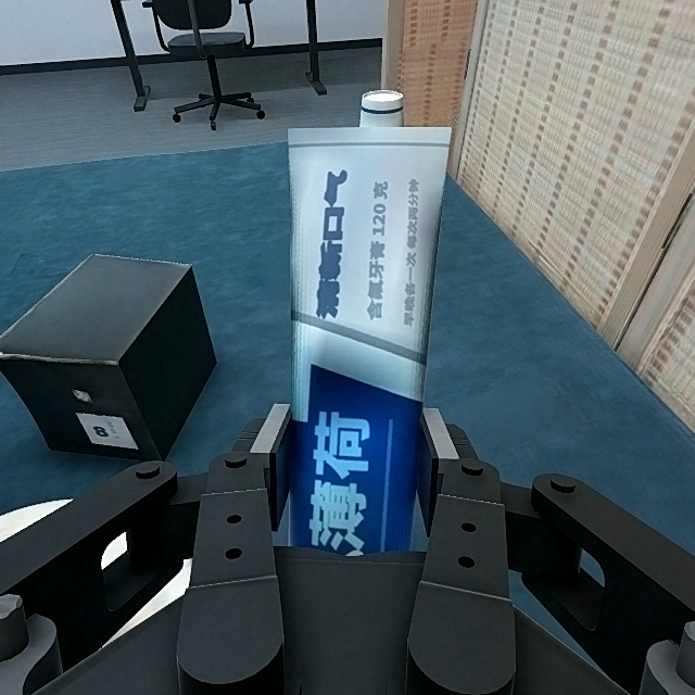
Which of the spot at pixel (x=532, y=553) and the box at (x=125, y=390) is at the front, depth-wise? the spot at pixel (x=532, y=553)
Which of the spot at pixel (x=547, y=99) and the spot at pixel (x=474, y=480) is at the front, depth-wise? the spot at pixel (x=474, y=480)
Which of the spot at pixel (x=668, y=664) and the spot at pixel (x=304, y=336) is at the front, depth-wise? the spot at pixel (x=668, y=664)
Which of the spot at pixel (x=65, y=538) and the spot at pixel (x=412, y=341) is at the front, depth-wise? the spot at pixel (x=65, y=538)
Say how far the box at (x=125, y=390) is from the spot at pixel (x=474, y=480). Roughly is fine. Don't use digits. twenty-five centimetres
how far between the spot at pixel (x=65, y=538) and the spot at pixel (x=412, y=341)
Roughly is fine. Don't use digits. ten centimetres
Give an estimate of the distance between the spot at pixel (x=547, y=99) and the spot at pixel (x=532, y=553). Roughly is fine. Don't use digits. fifty-five centimetres
